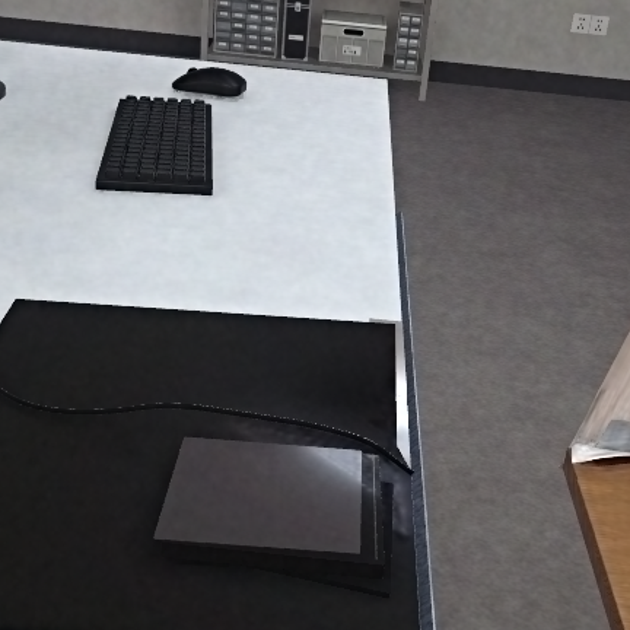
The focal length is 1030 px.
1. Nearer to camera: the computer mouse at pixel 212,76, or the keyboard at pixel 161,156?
The keyboard.
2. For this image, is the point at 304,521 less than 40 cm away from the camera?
No.
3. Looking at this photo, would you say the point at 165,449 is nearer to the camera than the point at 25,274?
Yes.
